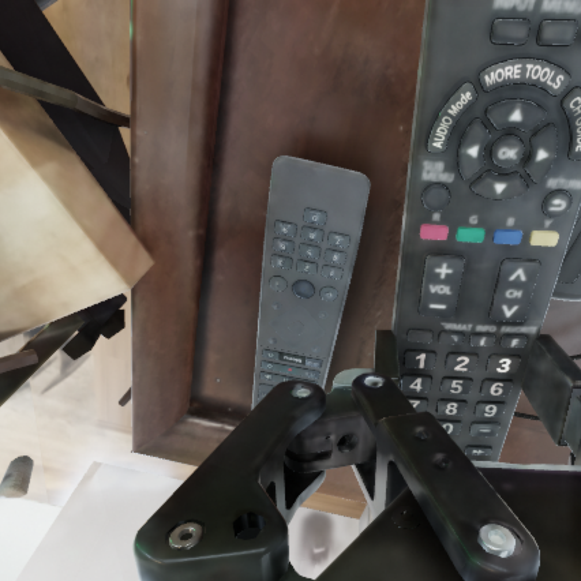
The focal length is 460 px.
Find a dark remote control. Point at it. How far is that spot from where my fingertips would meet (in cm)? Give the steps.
Where the fingertips would meet: pixel (457, 353), depth ≈ 16.7 cm
Dark remote control: pixel (311, 276), depth ≈ 23.7 cm
Forward = object depth - fingertip depth = 23.7 - 16.7 = 7.0 cm
Right of the fingertips ≈ -6.0 cm
Down from the fingertips ≈ -3.6 cm
Straight-line distance = sqrt(forward^2 + right^2 + down^2) = sqrt(7.0^2 + (-6.0)^2 + (-3.6)^2) = 9.9 cm
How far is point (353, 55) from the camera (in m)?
0.201
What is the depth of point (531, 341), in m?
0.155
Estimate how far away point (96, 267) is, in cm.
20.0
